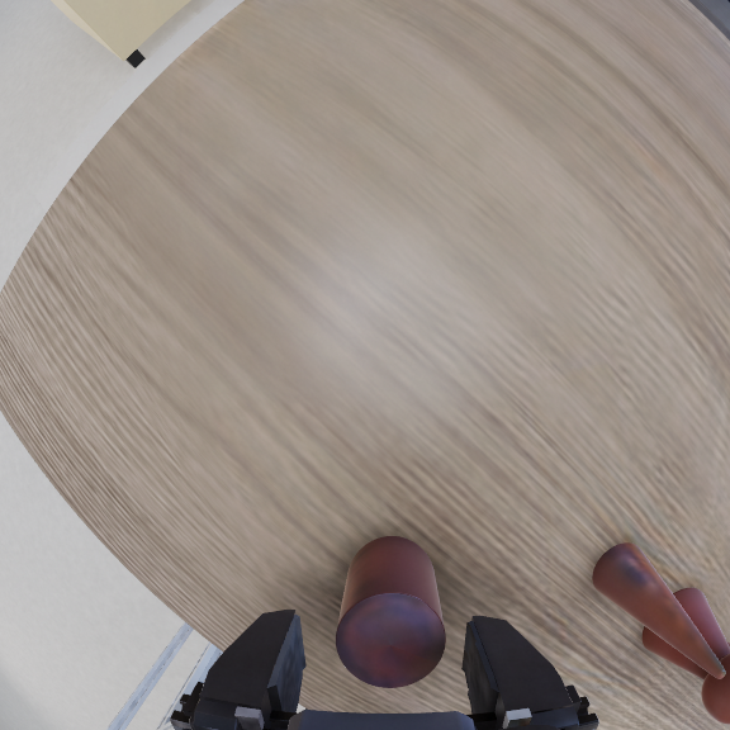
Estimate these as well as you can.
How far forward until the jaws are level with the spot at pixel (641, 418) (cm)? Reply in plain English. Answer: The approach-axis offset between the TCP and the spot at pixel (641, 418) is 3.5 cm.
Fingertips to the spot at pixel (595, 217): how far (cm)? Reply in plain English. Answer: The distance from the fingertips to the spot at pixel (595, 217) is 16.5 cm.
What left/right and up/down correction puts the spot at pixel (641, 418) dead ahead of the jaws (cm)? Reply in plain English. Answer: The horizontal and vertical correction to target the spot at pixel (641, 418) is 10.0 cm to the right and 6.3 cm up.
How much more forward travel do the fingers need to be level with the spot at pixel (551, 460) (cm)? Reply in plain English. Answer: In the pointing direction, the distance still to close between the jaws and the spot at pixel (551, 460) is 3.5 cm.
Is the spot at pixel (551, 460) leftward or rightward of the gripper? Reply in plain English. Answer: Relative to the end effector, the spot at pixel (551, 460) falls on the right.
